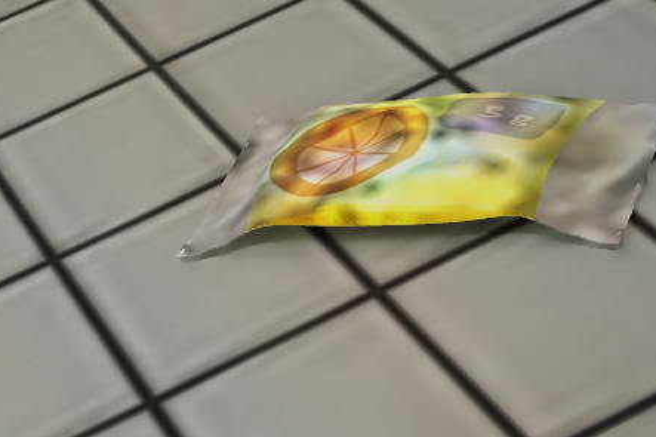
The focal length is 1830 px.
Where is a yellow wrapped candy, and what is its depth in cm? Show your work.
Position in the image: (311, 172)
Edges: (225, 178), (648, 165)
Span in the image = √((648 - 225)² + (178 - 165)²) = 423 px
True span ≈ 7.1 cm
Distance = focal length · true span / span in the image = 1830 · 7.1 / 423 = 30.7 cm
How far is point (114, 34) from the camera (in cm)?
37.0
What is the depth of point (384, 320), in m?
0.273
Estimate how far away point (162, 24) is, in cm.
36.8
